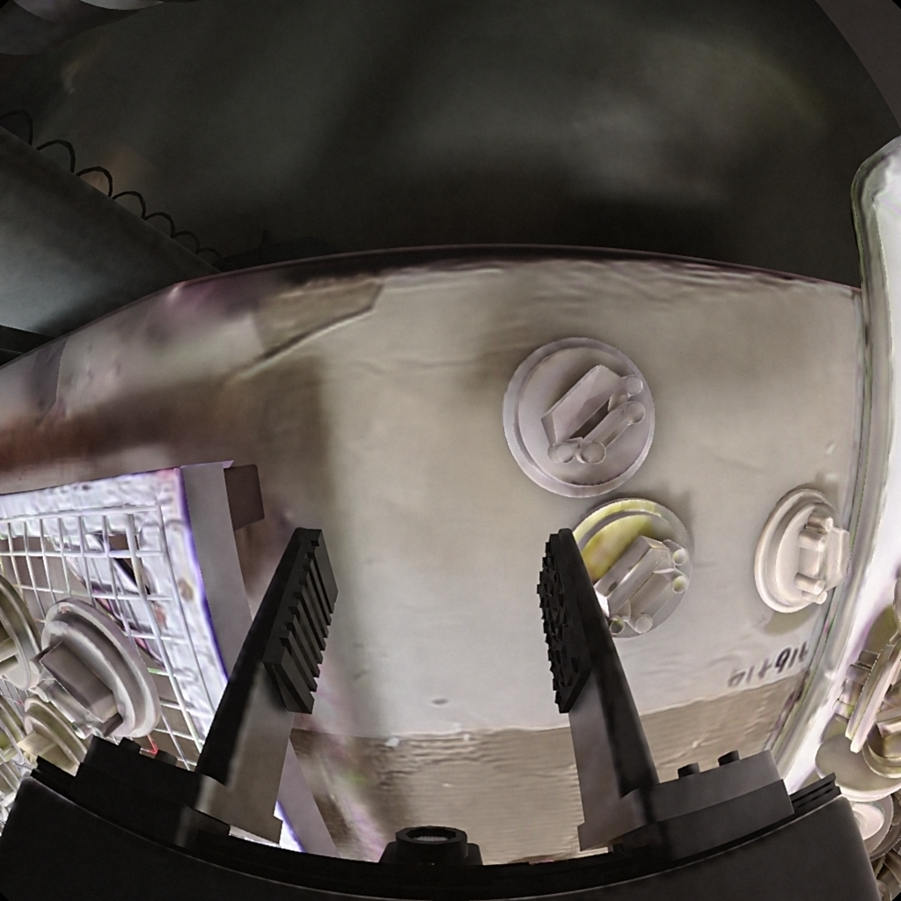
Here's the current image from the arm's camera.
Which sits nearest the claw tips: the white disc seen at 792,561 or the surface at 867,280? Answer: The white disc seen at 792,561.
Is the target, the surface at 843,611, left or right of where the fingers are? Answer: Right.
Horizontally speaking, is the surface at 640,397 right of the tool tip? True or false? Answer: True.
the depth at the surface at 843,611 in cm? No need to be exact. Answer: About 16 centimeters.
In the direction the gripper is pointing, how far off is the surface at 640,397 in cm? No need to be exact. Answer: About 8 centimeters.
